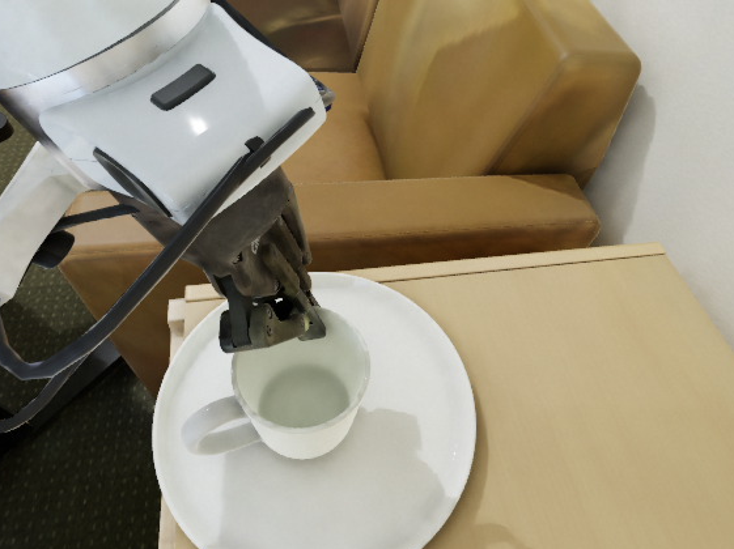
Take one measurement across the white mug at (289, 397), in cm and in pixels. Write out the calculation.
Physical size: about 13.1 cm
Endpoints: (194, 454), (368, 350)
Apparent size = sqrt((368 - 194)^2 + (454 - 350)^2) = 203 px
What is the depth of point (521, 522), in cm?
35.6
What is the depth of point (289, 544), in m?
0.328
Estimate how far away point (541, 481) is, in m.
0.375
